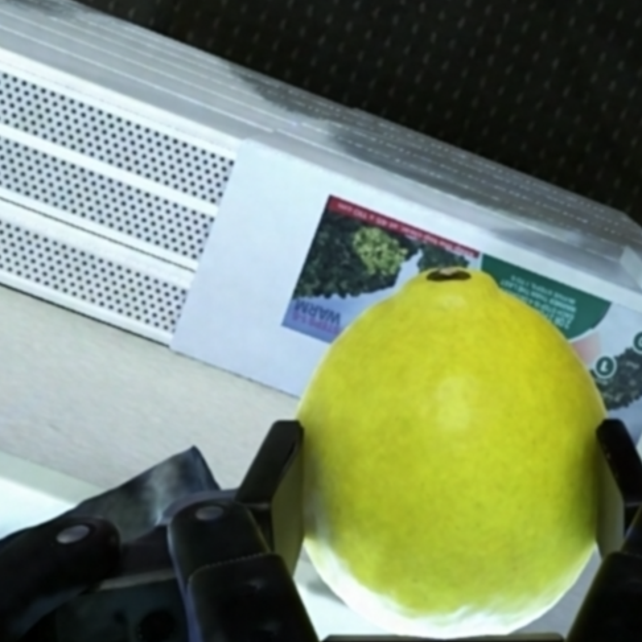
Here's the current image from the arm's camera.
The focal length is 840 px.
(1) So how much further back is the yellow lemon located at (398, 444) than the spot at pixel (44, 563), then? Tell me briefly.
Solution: Approximately 1.1 inches.
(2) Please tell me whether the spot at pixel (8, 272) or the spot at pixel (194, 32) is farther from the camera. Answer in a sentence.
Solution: The spot at pixel (194, 32) lies farther out.
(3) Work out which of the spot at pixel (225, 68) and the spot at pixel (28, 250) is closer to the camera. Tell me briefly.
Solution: Closer: the spot at pixel (28, 250)
